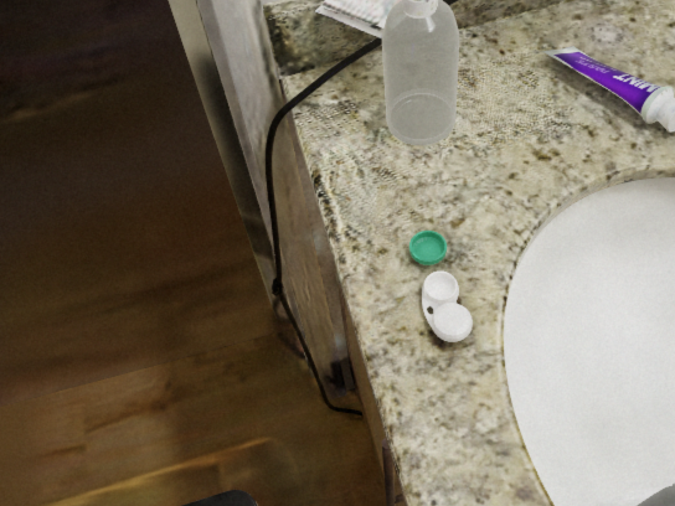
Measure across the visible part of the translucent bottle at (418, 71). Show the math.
Physical size ~ 6.4 cm
Edges: (383, 71), (457, 71)
Size in the image = 457 - 383 = 74 px
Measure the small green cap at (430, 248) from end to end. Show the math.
Physical size ~ 3.1 cm
Edges: (409, 248), (446, 248)
Size in the image = 446 - 409 = 37 px
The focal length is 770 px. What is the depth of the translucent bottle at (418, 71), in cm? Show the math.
Distance from the camera = focal length * physical size / size in the image = 770 * 6.4 / 74 = 66.6 cm
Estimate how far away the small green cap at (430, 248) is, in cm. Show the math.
Distance from the camera = focal length * physical size / size in the image = 770 * 3.1 / 37 = 64.5 cm
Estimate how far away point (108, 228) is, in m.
1.875
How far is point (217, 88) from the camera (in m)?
1.069
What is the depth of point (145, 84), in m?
2.148
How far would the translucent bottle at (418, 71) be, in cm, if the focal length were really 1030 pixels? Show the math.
Distance from the camera = focal length * physical size / size in the image = 1030 * 6.4 / 74 = 89.1 cm
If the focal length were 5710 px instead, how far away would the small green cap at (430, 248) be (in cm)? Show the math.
Distance from the camera = focal length * physical size / size in the image = 5710 * 3.1 / 37 = 478.4 cm
